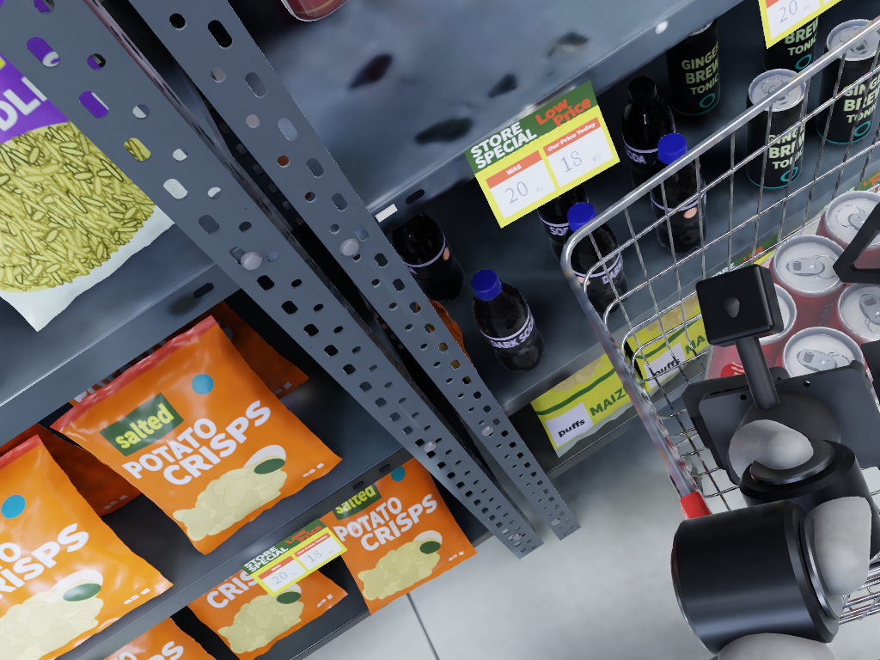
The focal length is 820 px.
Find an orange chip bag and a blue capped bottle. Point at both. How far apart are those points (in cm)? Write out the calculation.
Orange chip bag: pixel (161, 436), depth ≈ 79.0 cm
Blue capped bottle: pixel (515, 349), depth ≈ 85.3 cm
Difference across the image ≈ 35.8 cm
Depth difference = 85.3 − 79.0 = 6.3 cm
Straight-line distance = √(difference across the image² + depth difference²) = √(35.8² + 6.3²) = 36.4 cm
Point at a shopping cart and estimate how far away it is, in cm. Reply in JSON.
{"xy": [695, 504], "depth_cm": 51.4}
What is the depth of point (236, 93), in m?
0.463
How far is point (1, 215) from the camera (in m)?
0.522
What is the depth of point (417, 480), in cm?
114.4
